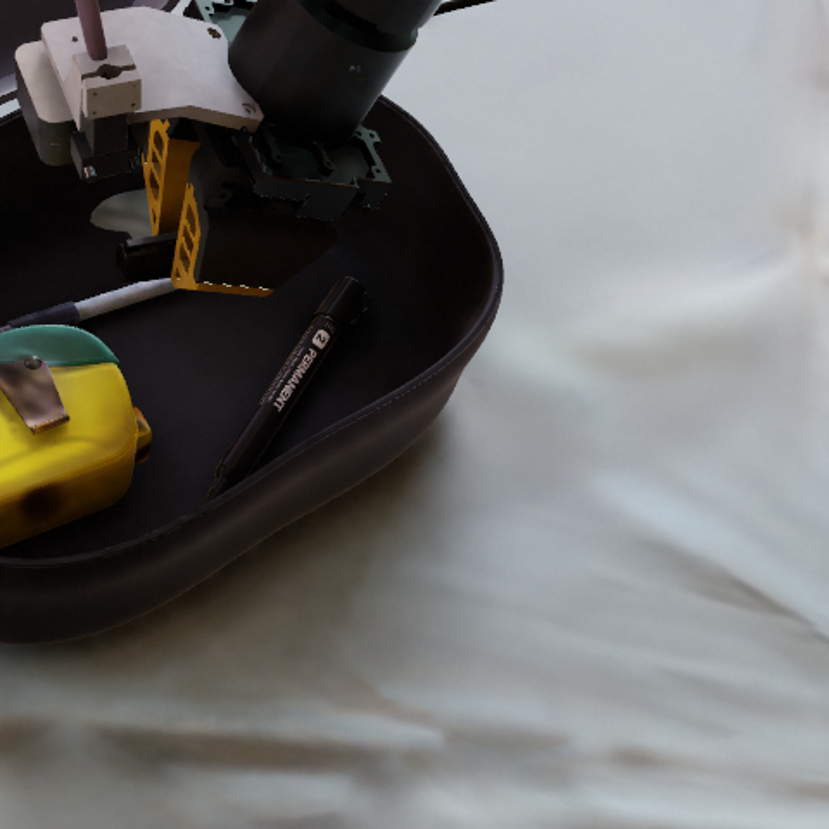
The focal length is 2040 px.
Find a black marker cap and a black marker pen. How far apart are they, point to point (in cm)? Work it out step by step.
Black marker cap: at (147, 266), depth ~ 81.0 cm
Black marker pen: at (344, 299), depth ~ 86.7 cm
Offset across the image ~ 8.1 cm
Depth offset = 86.7 - 81.0 = 5.7 cm
Total distance = sqrt(offset across the image**2 + depth offset**2) = sqrt(8.1**2 + 5.7**2) = 9.9 cm
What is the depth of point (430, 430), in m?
0.855
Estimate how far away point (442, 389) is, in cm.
80.1
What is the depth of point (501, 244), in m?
0.926
